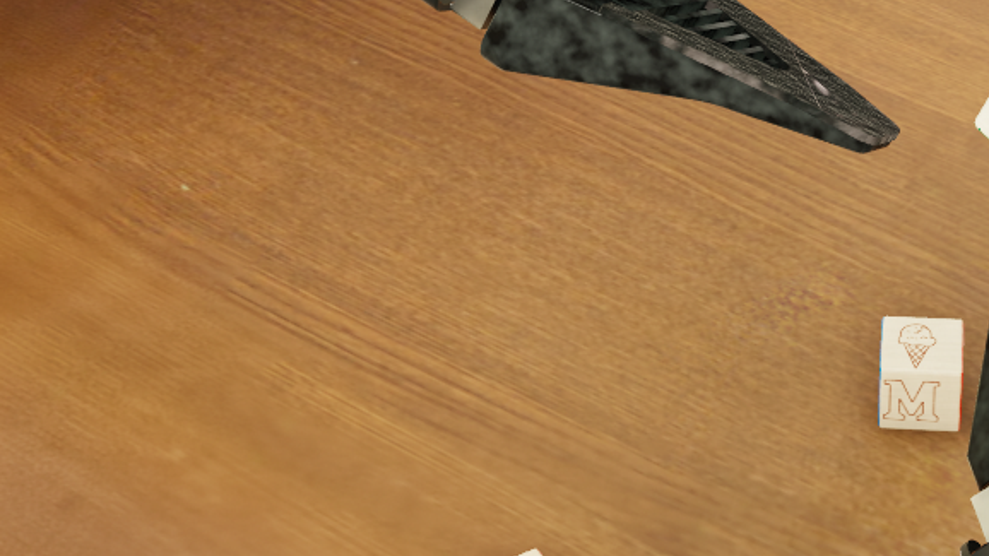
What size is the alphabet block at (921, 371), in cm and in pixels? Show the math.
Actual span ≈ 4.1 cm
Endpoints: (919, 429), (923, 318)
Apparent span = √((923 − 919)² + (429 − 318)²) = 111 px
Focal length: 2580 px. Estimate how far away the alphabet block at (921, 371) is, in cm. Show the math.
Depth = focal length × actual span ÷ apparent span = 2580 × 4.1 ÷ 111 = 95.3 cm
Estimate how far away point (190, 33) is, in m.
1.17
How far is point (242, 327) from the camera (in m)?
1.01
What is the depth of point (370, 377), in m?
0.98
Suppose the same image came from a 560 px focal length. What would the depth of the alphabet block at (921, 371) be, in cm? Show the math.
Depth = focal length × actual span ÷ apparent span = 560 × 4.1 ÷ 111 = 20.7 cm
